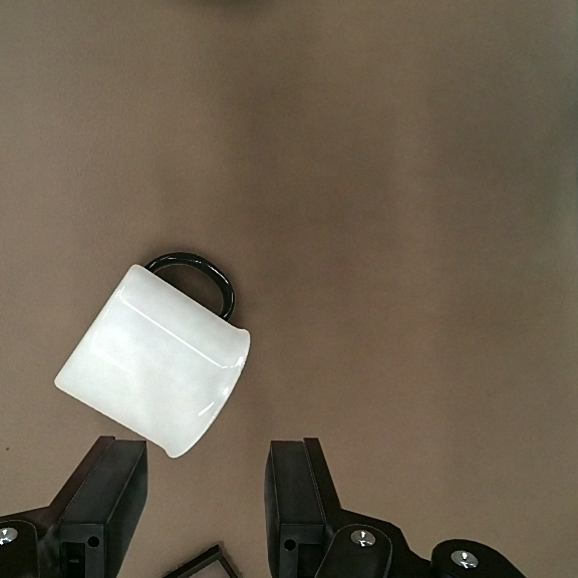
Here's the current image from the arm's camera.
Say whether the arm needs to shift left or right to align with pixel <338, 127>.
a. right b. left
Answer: a
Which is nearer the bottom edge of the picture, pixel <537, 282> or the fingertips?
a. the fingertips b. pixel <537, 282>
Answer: a
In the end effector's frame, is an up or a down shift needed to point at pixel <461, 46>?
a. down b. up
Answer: b
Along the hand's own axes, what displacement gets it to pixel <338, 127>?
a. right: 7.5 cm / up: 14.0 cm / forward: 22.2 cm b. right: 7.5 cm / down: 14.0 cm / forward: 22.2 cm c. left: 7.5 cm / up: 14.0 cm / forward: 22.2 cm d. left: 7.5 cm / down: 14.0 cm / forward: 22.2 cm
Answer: a
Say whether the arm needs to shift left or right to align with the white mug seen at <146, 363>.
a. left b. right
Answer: a
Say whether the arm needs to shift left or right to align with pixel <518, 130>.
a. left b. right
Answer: b
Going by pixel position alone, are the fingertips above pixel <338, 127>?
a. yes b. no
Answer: b
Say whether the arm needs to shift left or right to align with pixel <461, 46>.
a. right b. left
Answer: a
